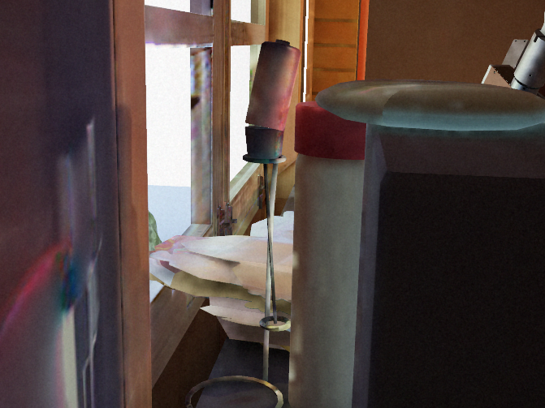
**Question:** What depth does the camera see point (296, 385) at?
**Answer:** 50.1 centimetres

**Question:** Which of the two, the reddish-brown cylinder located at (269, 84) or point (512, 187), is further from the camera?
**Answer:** the reddish-brown cylinder located at (269, 84)

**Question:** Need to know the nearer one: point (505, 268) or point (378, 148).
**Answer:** point (505, 268)

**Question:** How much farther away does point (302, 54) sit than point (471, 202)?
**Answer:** 163.6 centimetres

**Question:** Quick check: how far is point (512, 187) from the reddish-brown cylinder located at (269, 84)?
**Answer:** 31.6 centimetres

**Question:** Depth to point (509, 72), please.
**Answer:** 123.4 centimetres

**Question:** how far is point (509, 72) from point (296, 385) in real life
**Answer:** 90.4 centimetres

